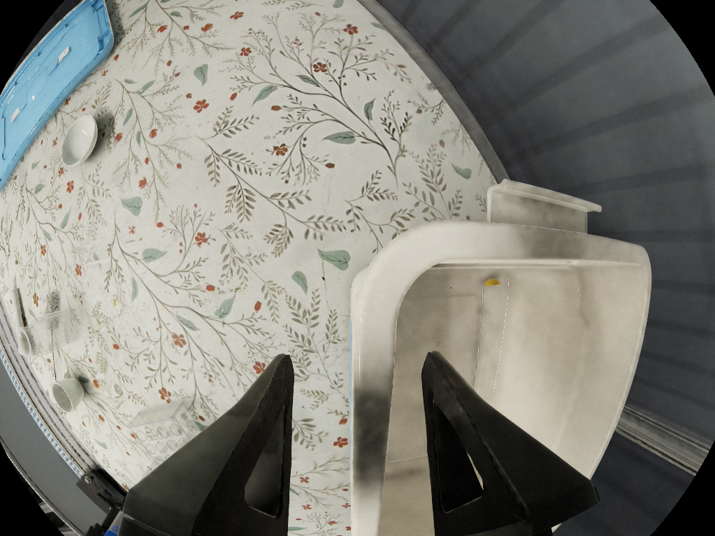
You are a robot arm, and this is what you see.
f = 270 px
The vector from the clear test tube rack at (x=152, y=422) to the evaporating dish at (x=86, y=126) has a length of 35.1 cm.
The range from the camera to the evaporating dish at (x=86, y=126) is 17.9 cm.
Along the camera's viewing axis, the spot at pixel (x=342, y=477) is 27.4 cm out.
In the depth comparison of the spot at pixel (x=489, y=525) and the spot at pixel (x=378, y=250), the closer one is the spot at pixel (x=489, y=525).
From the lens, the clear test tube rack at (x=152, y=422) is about 19.5 cm away.
